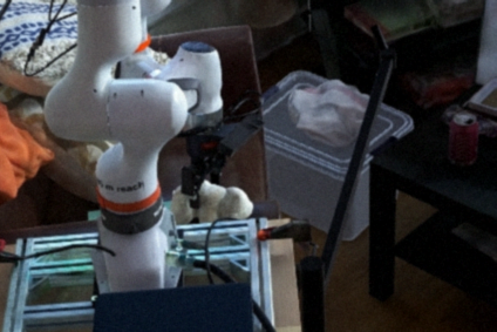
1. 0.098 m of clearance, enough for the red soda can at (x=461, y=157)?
yep
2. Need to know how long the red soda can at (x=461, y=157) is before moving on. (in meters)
about 0.13 m
